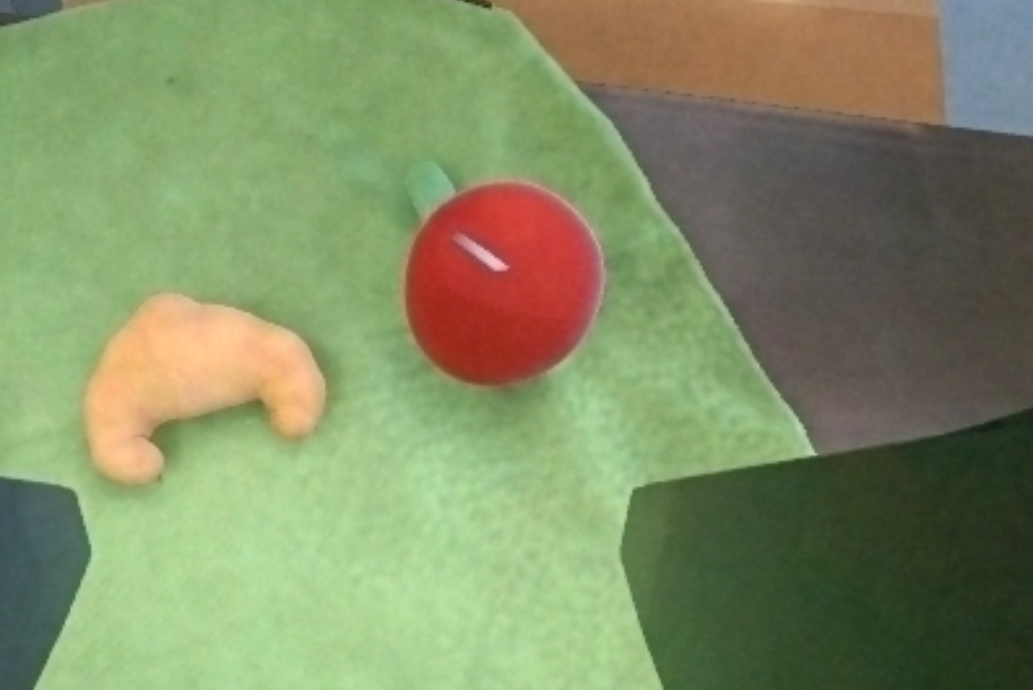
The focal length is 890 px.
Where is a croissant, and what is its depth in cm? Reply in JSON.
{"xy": [170, 376], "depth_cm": 22.0}
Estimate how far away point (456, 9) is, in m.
0.283
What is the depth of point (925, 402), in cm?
24.8
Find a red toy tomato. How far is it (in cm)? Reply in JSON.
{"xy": [474, 274], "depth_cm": 20.4}
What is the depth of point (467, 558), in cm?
23.0
